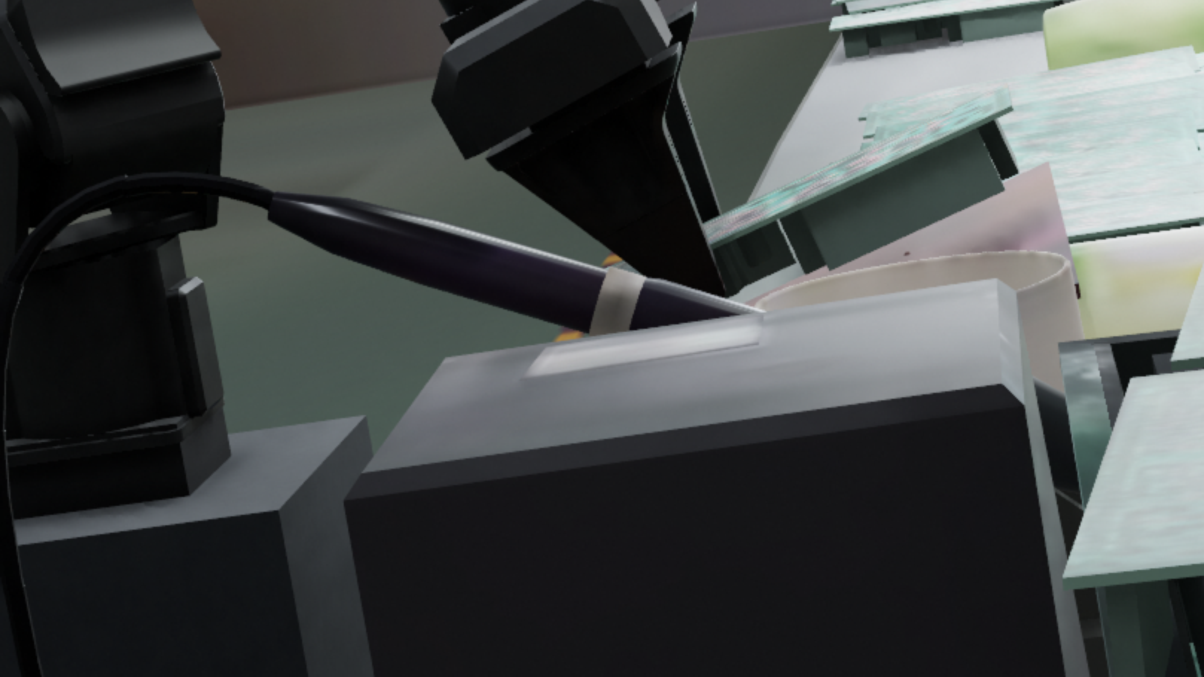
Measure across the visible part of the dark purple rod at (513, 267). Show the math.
Real size: about 1.5 cm
Edge pixels: (503, 308), (520, 244)
Apparent size = sqrt((520 - 503)^2 + (308 - 244)^2) = 66 px
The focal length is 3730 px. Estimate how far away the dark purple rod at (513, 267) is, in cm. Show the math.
Depth = focal length * real size / apparent size = 3730 * 1.5 / 66 = 84.8 cm
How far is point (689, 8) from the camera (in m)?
1.119
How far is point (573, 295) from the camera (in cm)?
83.0
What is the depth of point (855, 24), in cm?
215.8
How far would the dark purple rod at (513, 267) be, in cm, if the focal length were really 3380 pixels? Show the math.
Depth = focal length * real size / apparent size = 3380 * 1.5 / 66 = 76.8 cm
